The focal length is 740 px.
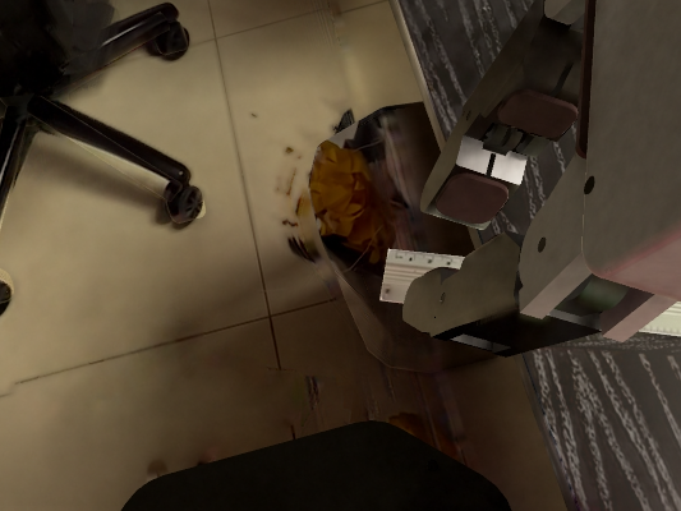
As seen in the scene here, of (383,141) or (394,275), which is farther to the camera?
(383,141)

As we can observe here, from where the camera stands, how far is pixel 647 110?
7.01 inches

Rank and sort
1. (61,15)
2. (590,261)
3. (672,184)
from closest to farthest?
1. (672,184)
2. (590,261)
3. (61,15)

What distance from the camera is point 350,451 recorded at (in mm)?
849

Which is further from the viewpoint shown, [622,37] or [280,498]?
[280,498]

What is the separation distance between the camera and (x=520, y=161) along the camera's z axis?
341 millimetres

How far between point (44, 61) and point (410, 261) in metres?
0.652

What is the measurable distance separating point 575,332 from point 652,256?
0.275 feet

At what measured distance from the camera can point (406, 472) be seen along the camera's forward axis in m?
0.830

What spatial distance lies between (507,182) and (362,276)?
0.496 meters

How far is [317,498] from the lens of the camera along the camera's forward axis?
83.2 cm

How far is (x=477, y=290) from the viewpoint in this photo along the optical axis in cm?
26.1

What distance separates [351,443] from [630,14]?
71.4 centimetres

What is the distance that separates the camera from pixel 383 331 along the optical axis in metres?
0.989

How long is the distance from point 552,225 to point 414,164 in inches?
23.03

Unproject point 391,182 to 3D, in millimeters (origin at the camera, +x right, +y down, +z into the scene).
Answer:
(56, -80, 798)

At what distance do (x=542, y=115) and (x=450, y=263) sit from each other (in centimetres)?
11.8

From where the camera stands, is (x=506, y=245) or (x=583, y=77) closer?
(x=583, y=77)

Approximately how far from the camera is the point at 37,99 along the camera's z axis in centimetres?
131.4

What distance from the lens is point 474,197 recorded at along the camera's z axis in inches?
13.70

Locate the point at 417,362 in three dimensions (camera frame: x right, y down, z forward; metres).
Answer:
(0.114, 0.158, 1.091)

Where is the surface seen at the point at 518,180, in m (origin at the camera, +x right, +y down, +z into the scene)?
(0.083, -0.035, 0.341)

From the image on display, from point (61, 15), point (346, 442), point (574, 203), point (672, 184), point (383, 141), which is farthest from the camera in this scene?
point (61, 15)
